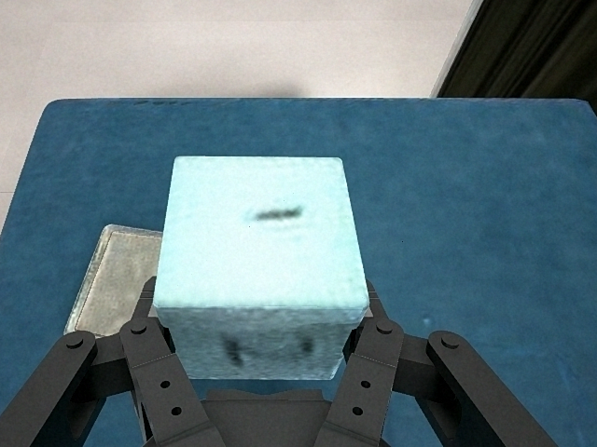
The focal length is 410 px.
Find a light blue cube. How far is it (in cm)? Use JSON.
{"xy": [230, 241], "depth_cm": 14.3}
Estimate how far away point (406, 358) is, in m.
0.13
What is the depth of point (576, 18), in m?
0.64
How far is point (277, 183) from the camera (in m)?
0.16
